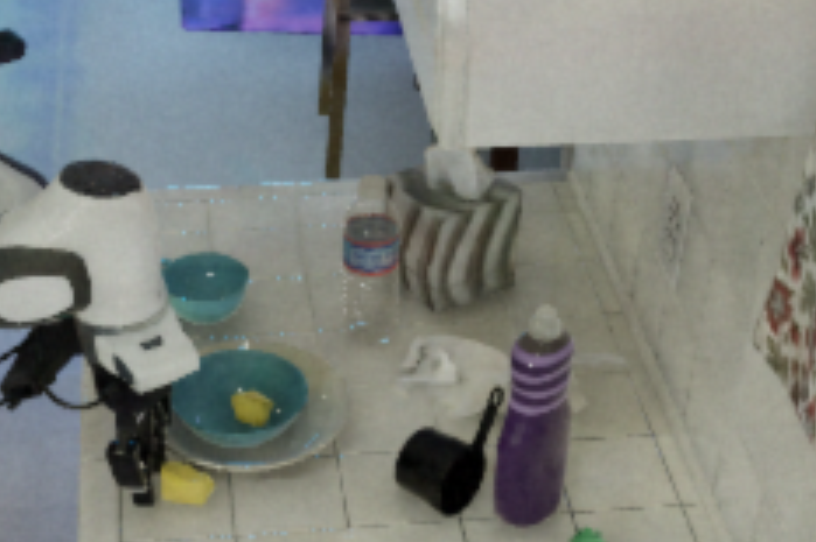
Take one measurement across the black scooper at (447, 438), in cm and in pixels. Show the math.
True size ≈ 6.9 cm
Endpoints: (424, 426), (486, 458)
Apparent size = √((486 - 424)² + (458 - 426)²) = 70 px
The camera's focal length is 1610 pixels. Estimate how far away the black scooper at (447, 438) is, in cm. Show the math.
Depth = focal length × true size / apparent size = 1610 × 6.9 / 70 = 158.7 cm
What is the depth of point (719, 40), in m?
1.15
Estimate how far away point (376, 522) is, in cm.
159.4
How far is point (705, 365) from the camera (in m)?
1.60
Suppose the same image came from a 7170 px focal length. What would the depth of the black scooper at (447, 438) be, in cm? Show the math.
Depth = focal length × true size / apparent size = 7170 × 6.9 / 70 = 706.8 cm
